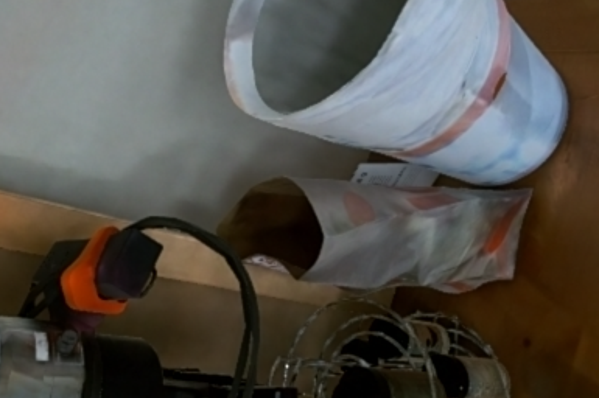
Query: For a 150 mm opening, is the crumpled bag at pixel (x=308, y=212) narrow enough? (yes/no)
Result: Yes.
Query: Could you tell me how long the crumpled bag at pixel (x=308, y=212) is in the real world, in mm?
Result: Roughly 323 mm.
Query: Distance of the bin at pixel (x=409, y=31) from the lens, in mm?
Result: Roughly 369 mm.
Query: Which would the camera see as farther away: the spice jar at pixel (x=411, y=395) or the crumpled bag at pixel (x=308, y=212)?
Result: The crumpled bag.
